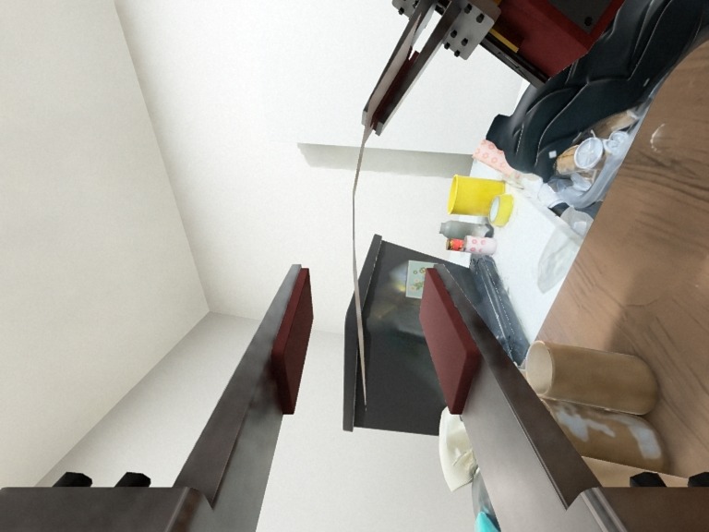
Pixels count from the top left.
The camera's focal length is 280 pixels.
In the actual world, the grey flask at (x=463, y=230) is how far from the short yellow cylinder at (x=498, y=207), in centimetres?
16.2 cm.
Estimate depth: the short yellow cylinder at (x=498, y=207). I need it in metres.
0.869 m.
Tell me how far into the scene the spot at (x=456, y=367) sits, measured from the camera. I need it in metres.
0.070 m.
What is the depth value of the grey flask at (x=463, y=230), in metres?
1.013 m.
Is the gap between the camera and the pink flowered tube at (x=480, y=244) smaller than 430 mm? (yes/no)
No.
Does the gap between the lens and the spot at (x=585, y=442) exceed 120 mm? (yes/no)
Yes.
